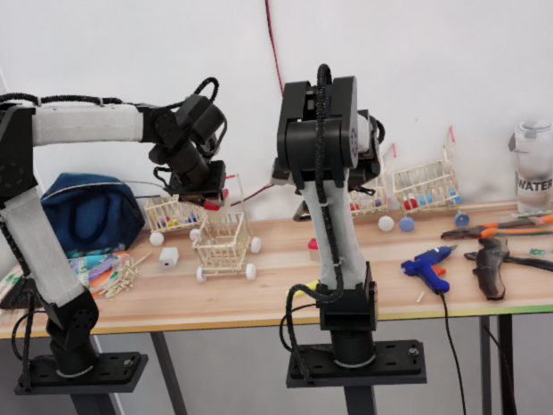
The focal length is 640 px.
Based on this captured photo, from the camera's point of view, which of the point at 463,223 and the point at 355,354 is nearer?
the point at 355,354

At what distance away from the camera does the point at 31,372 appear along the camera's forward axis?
42.37 inches

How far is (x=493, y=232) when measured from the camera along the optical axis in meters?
1.25

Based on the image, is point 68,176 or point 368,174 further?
point 68,176

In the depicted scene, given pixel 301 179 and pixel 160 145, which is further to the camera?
pixel 160 145

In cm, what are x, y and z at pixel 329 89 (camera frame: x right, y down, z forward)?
(7.0, -15.4, 82.8)

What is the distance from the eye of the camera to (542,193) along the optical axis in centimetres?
127.2

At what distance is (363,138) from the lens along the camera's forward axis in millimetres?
965

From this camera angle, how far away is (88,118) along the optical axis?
95.2cm

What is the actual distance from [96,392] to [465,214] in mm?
778

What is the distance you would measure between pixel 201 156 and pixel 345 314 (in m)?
0.40

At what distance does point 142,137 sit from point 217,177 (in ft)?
0.60

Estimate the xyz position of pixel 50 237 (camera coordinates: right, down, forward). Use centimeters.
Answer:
(-34.0, 4.5, 95.9)

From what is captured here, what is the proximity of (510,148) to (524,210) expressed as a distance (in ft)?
0.43

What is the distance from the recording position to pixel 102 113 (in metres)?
0.97

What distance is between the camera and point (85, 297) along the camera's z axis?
39.69 inches

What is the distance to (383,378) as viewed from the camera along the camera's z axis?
3.078 ft
